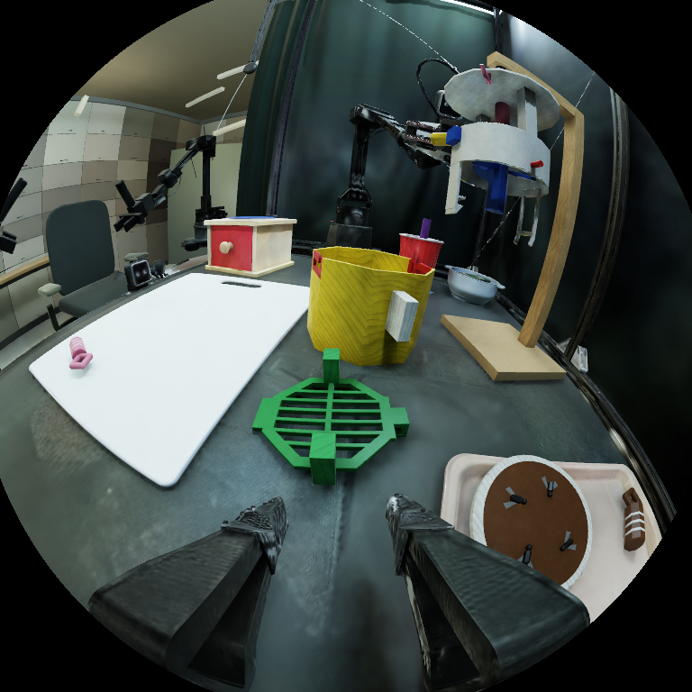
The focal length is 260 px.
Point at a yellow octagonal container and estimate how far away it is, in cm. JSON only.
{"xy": [363, 323], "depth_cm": 21.7}
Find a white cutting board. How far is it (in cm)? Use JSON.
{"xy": [203, 332], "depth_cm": 24.4}
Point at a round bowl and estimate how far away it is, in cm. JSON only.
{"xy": [455, 280], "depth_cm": 48.8}
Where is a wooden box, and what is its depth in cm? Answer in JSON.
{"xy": [242, 237], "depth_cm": 42.8}
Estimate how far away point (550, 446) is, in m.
0.161
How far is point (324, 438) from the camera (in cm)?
12.1
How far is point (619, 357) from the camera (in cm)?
19.1
